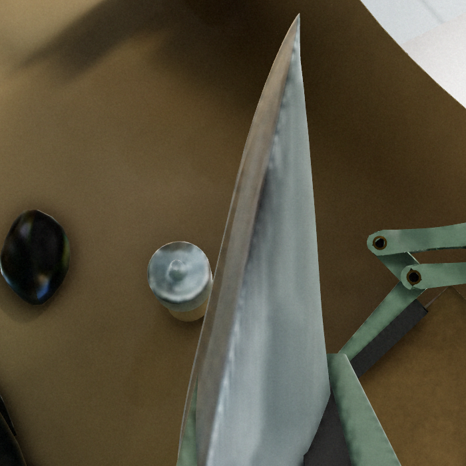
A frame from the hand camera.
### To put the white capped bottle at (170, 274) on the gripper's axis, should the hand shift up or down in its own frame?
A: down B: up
A

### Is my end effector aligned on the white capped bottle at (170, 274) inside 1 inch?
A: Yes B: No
B

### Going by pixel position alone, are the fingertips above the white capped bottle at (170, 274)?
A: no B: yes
A

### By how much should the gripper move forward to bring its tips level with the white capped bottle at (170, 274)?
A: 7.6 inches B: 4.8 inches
A

